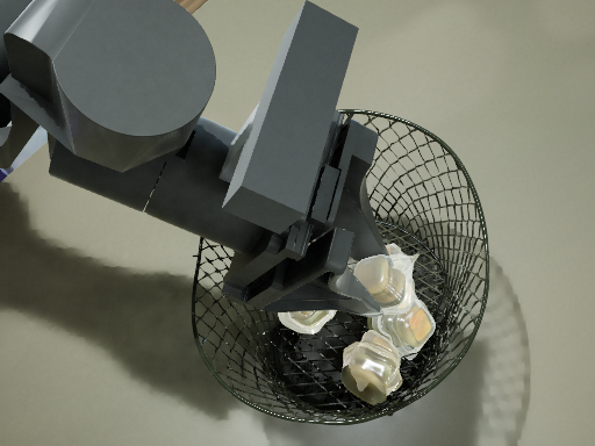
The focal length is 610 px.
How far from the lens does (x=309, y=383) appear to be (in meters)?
0.421

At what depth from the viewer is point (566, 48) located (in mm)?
518

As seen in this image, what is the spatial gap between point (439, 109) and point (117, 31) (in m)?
0.357

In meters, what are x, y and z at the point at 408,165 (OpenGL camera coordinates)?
(0.091, 0.047, -0.498)

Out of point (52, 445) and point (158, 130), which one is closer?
point (158, 130)

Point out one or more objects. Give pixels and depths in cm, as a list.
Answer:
- black mesh bin (289,389): 42.4 cm

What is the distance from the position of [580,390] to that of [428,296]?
113 millimetres

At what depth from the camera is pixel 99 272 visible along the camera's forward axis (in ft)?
1.707

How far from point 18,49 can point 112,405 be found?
1.039 feet

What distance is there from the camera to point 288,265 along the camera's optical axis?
1.039ft

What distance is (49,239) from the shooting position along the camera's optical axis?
1.811 ft

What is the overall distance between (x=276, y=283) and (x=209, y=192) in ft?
0.197

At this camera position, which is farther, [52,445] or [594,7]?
[594,7]

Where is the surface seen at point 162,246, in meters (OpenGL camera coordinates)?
(-0.116, -0.020, -0.518)

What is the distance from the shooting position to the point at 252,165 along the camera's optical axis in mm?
213

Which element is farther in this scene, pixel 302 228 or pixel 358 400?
pixel 358 400

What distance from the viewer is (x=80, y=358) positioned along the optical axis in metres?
0.483

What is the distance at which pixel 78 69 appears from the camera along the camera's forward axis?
0.207 meters
